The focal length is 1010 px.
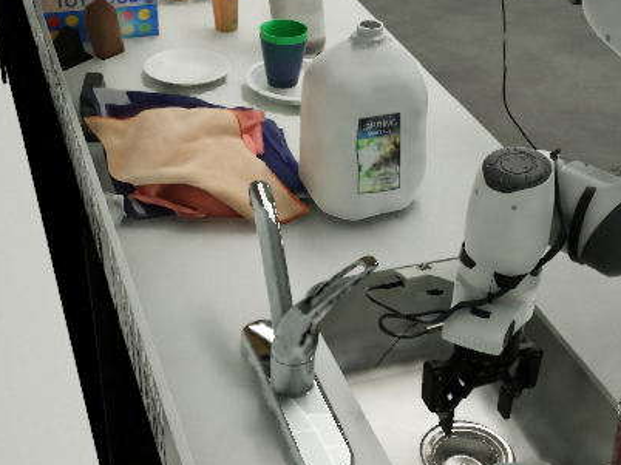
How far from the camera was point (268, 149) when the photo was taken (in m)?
1.48

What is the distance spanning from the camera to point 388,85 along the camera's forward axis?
4.166ft

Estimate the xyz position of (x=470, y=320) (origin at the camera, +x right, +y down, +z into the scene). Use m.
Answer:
(0.163, 0.090, 1.024)

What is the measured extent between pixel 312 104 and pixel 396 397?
39.3 cm

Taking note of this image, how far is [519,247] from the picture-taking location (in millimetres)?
996

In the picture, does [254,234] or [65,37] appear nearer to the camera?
[254,234]

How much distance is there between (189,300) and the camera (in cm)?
120.5

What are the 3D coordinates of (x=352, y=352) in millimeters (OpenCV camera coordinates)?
(56, 159, 1333)

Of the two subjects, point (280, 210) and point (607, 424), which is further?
point (280, 210)

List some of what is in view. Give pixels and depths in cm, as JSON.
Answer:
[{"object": "beige cloth", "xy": [141, 153], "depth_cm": 136.0}, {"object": "white plastic gallon jug", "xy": [373, 105], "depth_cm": 126.5}]

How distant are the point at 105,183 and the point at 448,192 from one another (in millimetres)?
480

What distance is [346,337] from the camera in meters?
1.32

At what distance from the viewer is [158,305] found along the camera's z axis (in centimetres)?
119.6

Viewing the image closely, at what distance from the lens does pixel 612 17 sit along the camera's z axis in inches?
40.08

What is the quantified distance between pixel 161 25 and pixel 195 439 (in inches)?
42.39

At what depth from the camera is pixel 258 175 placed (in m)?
1.35

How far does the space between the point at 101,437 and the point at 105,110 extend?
836 mm

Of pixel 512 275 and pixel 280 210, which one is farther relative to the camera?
pixel 280 210
